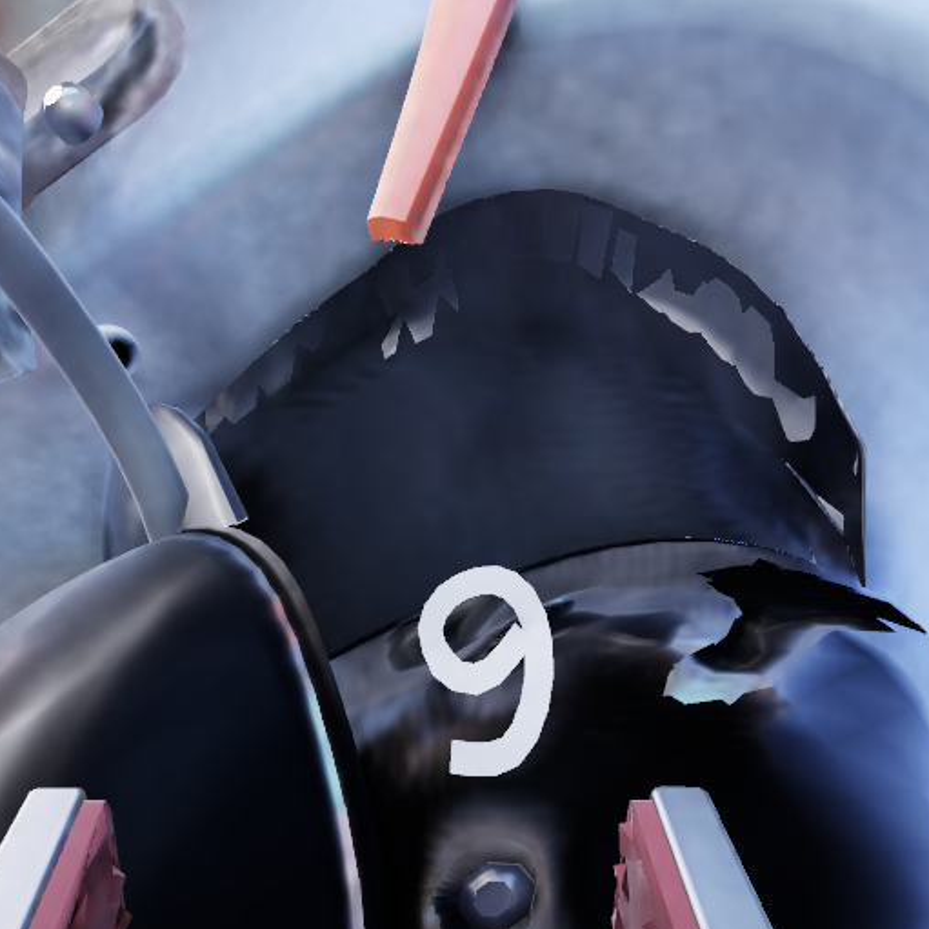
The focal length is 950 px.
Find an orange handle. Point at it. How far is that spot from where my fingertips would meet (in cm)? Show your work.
Where the fingertips would meet: at (369, 862), depth ≈ 9.4 cm
Orange handle: at (419, 186), depth ≈ 21.5 cm
Forward = object depth − fingertip depth = 21.5 − 9.4 = 12.1 cm
Right of the fingertips ≈ 0.8 cm
Down from the fingertips ≈ -10.8 cm
Distance = √(forward² + right² + down²) = √(12.1² + 0.8² + (-10.8)²) = 16.2 cm
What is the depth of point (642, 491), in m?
0.242
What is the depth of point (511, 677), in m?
0.163
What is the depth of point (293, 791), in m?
0.147
